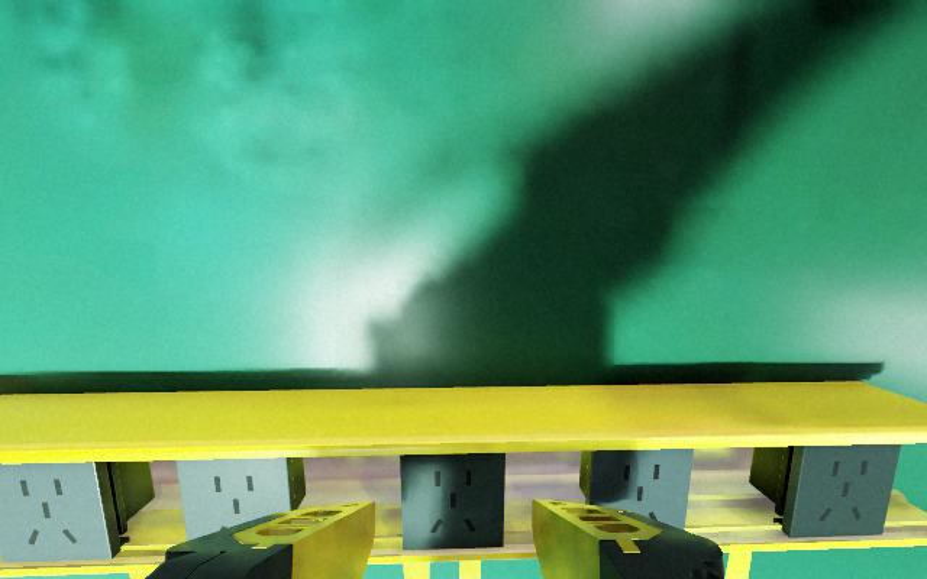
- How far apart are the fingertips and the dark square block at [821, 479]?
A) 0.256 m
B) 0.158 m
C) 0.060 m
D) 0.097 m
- B)
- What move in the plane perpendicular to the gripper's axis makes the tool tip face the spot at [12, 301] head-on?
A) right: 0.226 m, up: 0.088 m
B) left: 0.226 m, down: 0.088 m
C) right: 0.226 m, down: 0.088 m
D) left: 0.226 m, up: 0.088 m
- D)
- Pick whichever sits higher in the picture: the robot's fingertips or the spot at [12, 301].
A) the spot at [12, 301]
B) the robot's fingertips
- A)
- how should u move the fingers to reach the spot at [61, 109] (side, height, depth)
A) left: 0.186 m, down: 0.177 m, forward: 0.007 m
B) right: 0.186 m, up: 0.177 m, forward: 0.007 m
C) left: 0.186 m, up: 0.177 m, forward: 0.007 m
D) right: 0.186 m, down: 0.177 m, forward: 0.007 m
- C)
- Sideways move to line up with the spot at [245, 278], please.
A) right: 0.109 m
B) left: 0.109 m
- B)
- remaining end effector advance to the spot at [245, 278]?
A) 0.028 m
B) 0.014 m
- A)
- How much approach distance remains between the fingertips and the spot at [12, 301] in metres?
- 0.027 m
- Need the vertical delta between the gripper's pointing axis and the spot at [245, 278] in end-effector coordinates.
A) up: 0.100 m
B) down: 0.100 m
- A)
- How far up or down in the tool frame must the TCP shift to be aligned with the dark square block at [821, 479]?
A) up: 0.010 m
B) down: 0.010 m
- A)
